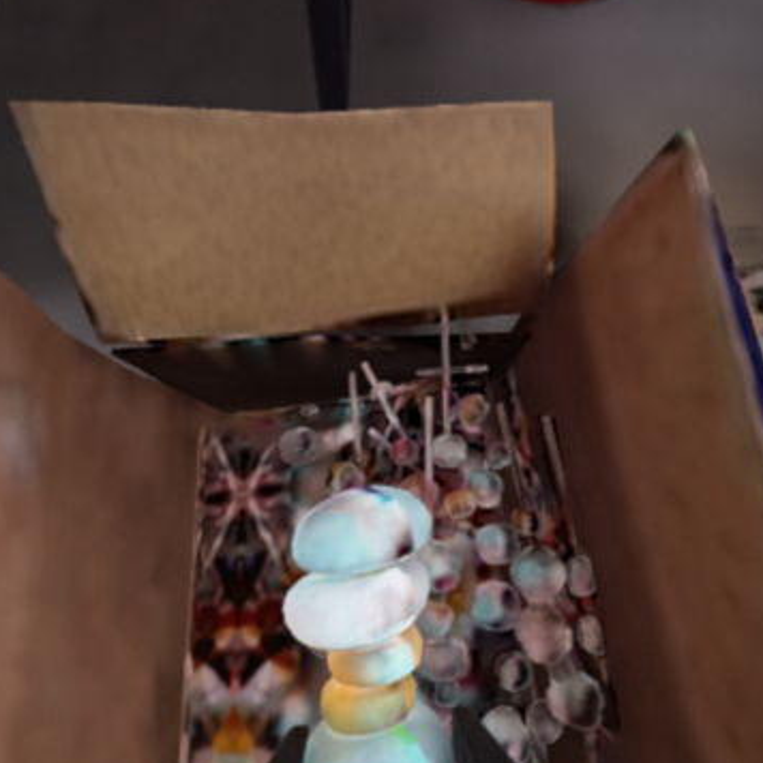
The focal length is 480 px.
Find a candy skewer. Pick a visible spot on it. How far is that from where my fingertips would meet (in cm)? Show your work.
Where the fingertips would meet: pixel (380, 745), depth ≈ 8.8 cm
Candy skewer: pixel (363, 601), depth ≈ 7.7 cm
Ahead = object depth − fingertip depth = 7.7 − 8.8 = -1.1 cm
Right of the fingertips ≈ -0.3 cm
Down from the fingertips ≈ -3.2 cm
Distance = √(ahead² + right² + down²) = √((-1.1)² + (-0.3)² + (-3.2)²) = 3.4 cm
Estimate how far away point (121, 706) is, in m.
0.296
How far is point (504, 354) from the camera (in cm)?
36.8
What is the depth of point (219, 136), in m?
0.255
